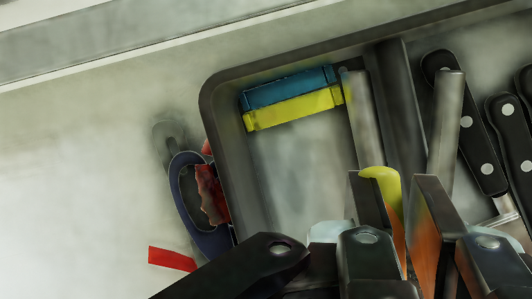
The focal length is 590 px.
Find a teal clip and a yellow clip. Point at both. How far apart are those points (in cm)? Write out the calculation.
Teal clip: pixel (251, 97), depth: about 37.5 cm
Yellow clip: pixel (315, 102), depth: about 37.3 cm
Offset in the image plane: about 4.1 cm
Depth offset = 37.5 - 37.3 = 0.2 cm
Straight-line distance = sqrt(offset in the image plane^2 + depth offset^2) = sqrt(4.1^2 + 0.2^2) = 4.1 cm
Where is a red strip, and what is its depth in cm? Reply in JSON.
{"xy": [163, 256], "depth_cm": 42.2}
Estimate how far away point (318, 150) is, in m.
0.39
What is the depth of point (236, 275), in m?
0.11
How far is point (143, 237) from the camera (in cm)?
42.1
